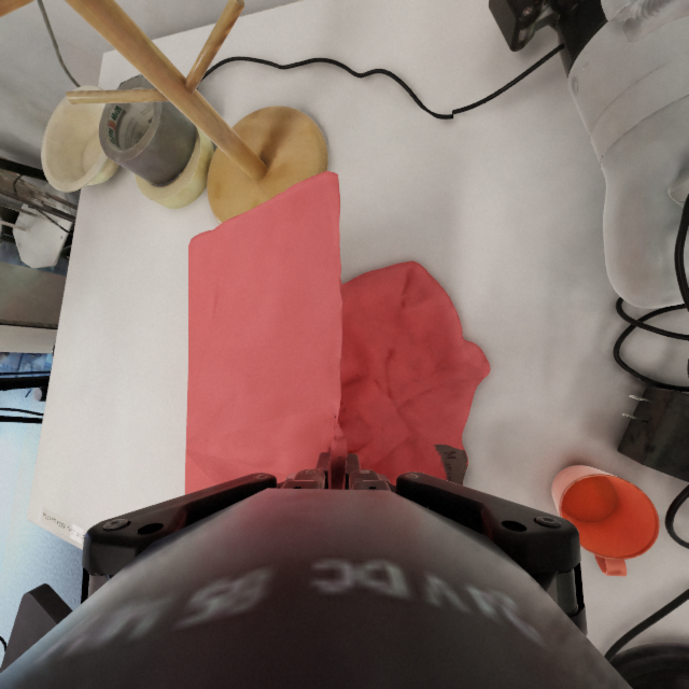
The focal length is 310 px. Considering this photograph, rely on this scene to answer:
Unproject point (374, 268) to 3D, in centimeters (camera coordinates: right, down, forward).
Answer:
(3.2, -8.1, 32.7)

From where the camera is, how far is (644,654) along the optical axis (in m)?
0.231

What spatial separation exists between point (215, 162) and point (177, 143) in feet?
0.145

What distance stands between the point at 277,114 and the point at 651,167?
361 millimetres

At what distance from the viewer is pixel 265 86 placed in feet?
1.277

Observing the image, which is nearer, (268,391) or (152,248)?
(268,391)

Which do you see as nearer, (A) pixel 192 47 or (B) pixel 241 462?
(B) pixel 241 462

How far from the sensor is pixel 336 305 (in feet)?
0.577

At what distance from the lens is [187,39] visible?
43.9cm

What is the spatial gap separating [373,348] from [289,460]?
0.526ft

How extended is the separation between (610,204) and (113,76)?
700 mm

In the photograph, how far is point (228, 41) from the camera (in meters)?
0.414

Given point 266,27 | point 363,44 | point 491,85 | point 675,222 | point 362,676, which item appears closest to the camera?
point 362,676

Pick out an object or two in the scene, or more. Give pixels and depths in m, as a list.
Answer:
- wooden mug tree (256, 177): 0.359 m
- pale yellow tape roll (190, 185): 0.393 m
- thin cable (308, 60): 0.364 m
- orange-red cup (631, 516): 0.230 m

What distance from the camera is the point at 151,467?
1.347 ft

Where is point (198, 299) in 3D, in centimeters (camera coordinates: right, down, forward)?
(-10.9, -3.3, 22.9)

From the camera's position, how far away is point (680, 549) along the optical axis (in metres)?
0.234

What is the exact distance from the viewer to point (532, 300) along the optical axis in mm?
277
